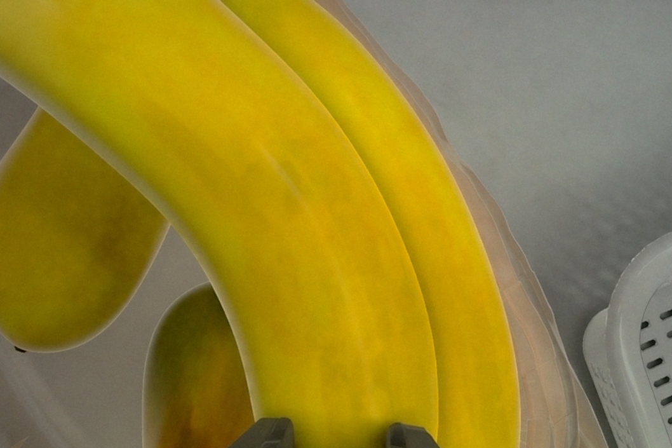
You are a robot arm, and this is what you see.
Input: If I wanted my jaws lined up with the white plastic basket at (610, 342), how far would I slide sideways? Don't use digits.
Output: right eighty-six millimetres
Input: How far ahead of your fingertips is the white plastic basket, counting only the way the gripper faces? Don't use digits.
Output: one hundred seven millimetres
